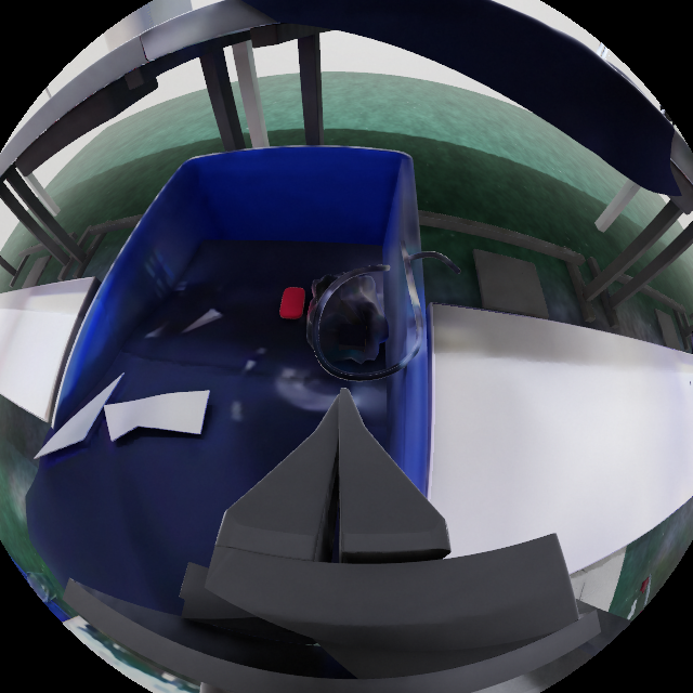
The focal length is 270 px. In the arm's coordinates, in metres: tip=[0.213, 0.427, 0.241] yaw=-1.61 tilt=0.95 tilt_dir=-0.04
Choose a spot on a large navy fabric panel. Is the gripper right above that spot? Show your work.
Large navy fabric panel: pixel (525, 96)
Going straight down, the gripper lands at: (343, 429)
Gap right in the image ≈ 0.150 m
Gap up in the image ≈ 0.241 m
Image right, in the arm's axes = (cos(yaw), sin(yaw)) = (cos(-1.61), sin(-1.61)) = (-0.039, -0.999)
Image up, in the arm's axes = (-sin(yaw), cos(yaw)) = (0.999, -0.039)
Move = gap right * image right + gap up * image up = 0.150 * (-0.039, -0.999) + 0.241 * (0.999, -0.039) = (0.235, -0.159) m
New position = tip + move = (0.213, 0.427) + (0.235, -0.159) = (0.448, 0.268) m
Length of the move = sqrt(0.235^2 + (-0.159)^2) = 0.284 m
Lined up (within 0.02 m)? 0.284 >= 0.02, so no
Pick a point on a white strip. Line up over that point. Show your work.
White strip: pixel (162, 406)
Going straight down, the gripper lands at: (343, 429)
Gap right in the image ≈ -0.189 m
Gap up in the image ≈ 0.000 m
Image right, in the arm's axes = (cos(yaw), sin(yaw)) = (cos(-1.61), sin(-1.61)) = (-0.039, -0.999)
Image up, in the arm's axes = (-sin(yaw), cos(yaw)) = (0.999, -0.039)
Move = gap right * image right + gap up * image up = -0.189 * (-0.039, -0.999) + 0.000 * (0.999, -0.039) = (0.007, 0.189) m
New position = tip + move = (0.213, 0.427) + (0.007, 0.189) = (0.220, 0.616) m
Length of the move = sqrt(0.007^2 + 0.189^2) = 0.189 m
Lined up before the move (within 0.02 m)? 0.189 >= 0.02, so no
